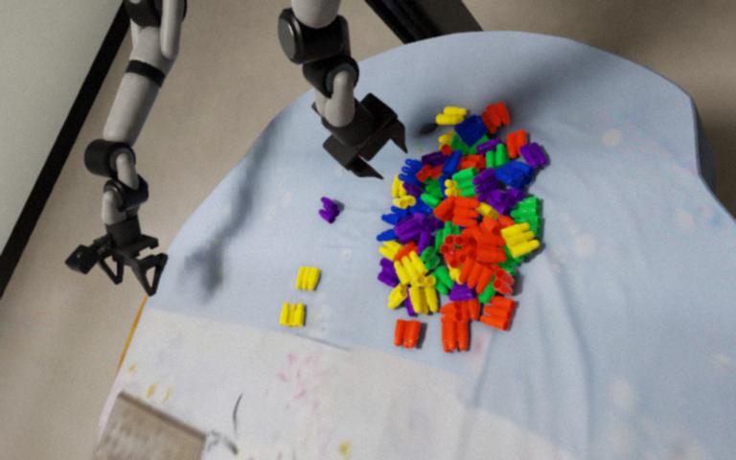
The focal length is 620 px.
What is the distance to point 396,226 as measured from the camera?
960mm

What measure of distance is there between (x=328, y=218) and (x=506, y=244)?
1.145 feet

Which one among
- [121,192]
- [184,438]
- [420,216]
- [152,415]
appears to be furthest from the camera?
[152,415]

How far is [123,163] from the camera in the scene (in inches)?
39.90

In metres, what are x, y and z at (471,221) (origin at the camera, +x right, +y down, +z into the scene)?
(0.148, -0.012, 0.882)

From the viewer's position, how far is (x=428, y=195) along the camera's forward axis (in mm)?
927

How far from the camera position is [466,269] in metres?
0.840

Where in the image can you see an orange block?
(454, 261)

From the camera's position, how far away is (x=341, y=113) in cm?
78.0

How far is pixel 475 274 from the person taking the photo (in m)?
0.833

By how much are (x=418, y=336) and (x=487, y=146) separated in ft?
0.980

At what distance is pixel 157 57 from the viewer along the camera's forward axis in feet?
3.454

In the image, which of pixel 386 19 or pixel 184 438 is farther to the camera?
pixel 386 19

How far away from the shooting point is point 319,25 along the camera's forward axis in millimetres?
689

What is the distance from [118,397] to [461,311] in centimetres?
78.9

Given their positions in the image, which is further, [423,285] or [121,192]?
[121,192]

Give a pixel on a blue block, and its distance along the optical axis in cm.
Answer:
(505,172), 87.5 cm

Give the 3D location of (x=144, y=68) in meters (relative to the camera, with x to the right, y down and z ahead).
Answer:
(-0.379, -0.274, 1.044)

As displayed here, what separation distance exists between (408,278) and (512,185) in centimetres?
20.1

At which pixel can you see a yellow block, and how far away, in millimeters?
(408,270), 913 millimeters
